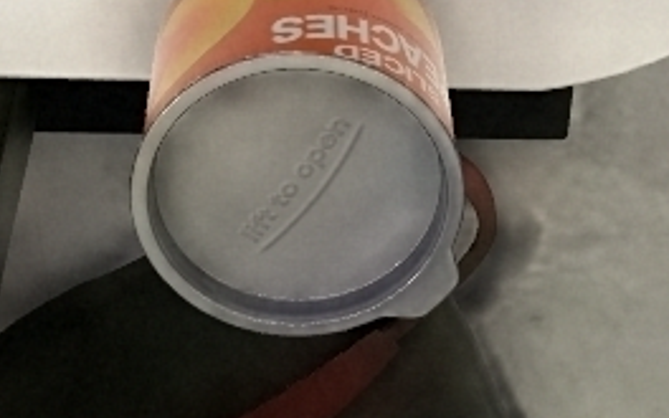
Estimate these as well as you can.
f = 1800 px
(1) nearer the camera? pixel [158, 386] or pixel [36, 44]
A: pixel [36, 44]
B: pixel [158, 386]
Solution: A
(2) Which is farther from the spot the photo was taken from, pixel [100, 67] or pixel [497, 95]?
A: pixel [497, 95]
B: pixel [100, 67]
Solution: A
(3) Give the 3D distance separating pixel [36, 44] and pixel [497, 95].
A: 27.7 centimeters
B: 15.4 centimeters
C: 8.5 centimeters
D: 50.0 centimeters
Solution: D
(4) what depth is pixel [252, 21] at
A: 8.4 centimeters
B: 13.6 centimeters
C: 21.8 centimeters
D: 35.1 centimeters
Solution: D
